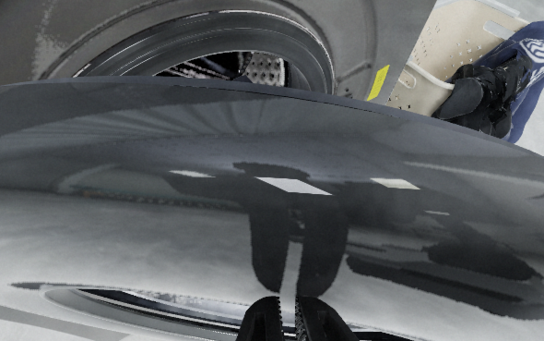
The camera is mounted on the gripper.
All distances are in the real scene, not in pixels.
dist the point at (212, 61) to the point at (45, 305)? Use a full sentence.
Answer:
In the real scene, the point at (212, 61) and the point at (45, 305) are separated by 49.3 cm, point to point.
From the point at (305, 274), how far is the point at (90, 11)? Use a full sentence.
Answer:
The direct distance between the point at (305, 274) and the point at (90, 11) works out to 19.3 cm.
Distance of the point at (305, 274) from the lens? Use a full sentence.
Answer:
The range from the camera to the point at (305, 274) is 6.5 cm.
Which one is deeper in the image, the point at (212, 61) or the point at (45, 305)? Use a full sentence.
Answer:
Measured from the camera, the farther of the point at (45, 305) and the point at (212, 61) is the point at (212, 61).
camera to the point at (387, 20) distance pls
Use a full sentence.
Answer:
Relative to the camera, the point at (387, 20) sits at a depth of 31.0 cm.
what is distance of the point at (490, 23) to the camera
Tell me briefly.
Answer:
The depth of the point at (490, 23) is 140.1 cm.
